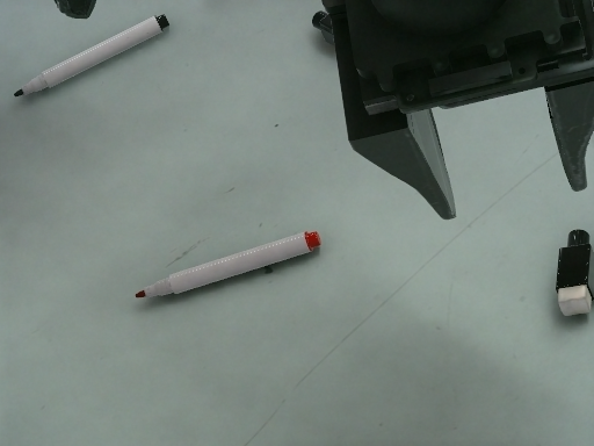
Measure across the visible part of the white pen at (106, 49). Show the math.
Physical size ≈ 8.9 cm
Edge pixels: (13, 96), (167, 19)
Size in the image = √((167 - 13)² + (96 - 19)²) = 172 px
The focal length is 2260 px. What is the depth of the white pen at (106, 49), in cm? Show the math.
Depth = focal length × physical size / size in the image = 2260 × 8.9 / 172 = 116.9 cm
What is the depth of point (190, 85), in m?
1.136
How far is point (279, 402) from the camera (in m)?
0.953
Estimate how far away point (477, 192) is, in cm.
100.1
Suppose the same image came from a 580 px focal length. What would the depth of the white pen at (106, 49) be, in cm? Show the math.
Depth = focal length × physical size / size in the image = 580 × 8.9 / 172 = 30.0 cm
